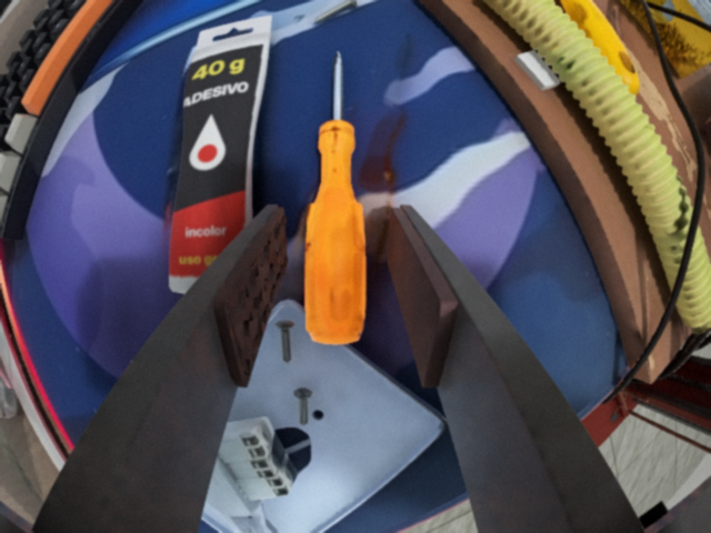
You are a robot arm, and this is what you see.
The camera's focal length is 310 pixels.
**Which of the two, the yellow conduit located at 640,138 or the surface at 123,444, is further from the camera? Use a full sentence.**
As for the yellow conduit located at 640,138 and the surface at 123,444, the farther away is the yellow conduit located at 640,138.

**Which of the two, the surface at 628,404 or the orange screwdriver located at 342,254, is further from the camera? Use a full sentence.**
As for the surface at 628,404 and the orange screwdriver located at 342,254, the farther away is the surface at 628,404.

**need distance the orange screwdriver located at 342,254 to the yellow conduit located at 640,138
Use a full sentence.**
Between the orange screwdriver located at 342,254 and the yellow conduit located at 640,138, the distance is 4.6 inches.

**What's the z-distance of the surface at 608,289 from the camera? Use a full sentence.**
The camera sees the surface at 608,289 at a depth of 4.2 inches.

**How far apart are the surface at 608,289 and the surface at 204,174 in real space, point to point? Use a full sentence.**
The real-world distance between the surface at 608,289 and the surface at 204,174 is approximately 6.6 inches.

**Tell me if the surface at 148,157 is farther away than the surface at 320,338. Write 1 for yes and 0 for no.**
1

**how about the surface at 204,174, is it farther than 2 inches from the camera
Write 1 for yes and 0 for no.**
1

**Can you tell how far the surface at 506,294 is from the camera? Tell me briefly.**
The depth of the surface at 506,294 is 4.3 inches.

